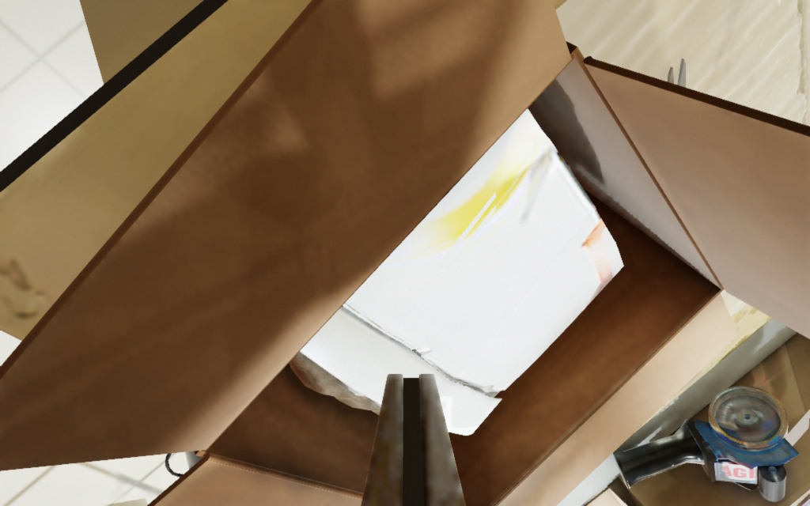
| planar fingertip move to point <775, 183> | Right by 13 centimeters, up by 6 centimeters |
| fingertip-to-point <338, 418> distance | 23 centimeters |
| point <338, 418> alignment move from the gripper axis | Left by 4 centimeters, down by 12 centimeters |
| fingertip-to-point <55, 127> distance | 27 centimeters |
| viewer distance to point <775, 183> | 22 centimeters |
